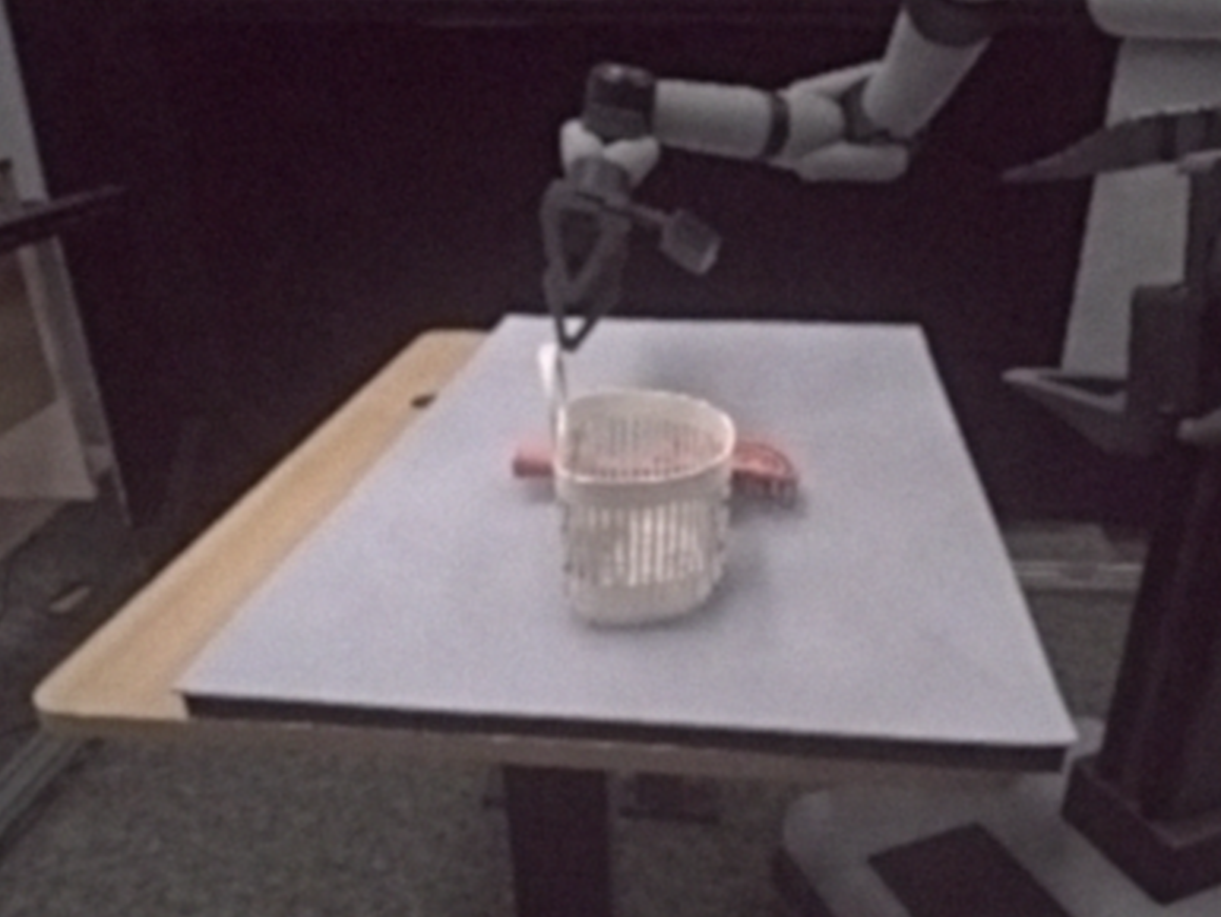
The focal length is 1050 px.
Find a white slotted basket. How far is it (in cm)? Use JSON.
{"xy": [643, 592], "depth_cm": 64.5}
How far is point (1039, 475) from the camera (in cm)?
222.5
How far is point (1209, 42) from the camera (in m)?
0.73
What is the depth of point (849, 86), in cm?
106.3
